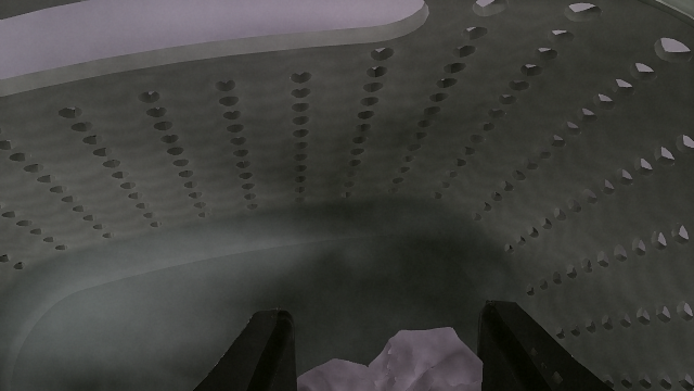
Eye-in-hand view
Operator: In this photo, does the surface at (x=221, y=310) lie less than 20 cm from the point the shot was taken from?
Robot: yes
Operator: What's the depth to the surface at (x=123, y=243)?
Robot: 16.1 cm
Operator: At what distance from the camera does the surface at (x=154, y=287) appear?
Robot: 16.4 cm
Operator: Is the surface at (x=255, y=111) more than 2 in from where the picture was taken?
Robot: yes
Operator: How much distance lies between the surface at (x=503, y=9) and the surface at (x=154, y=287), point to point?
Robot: 10.5 cm
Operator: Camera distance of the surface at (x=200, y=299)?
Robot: 16.4 cm
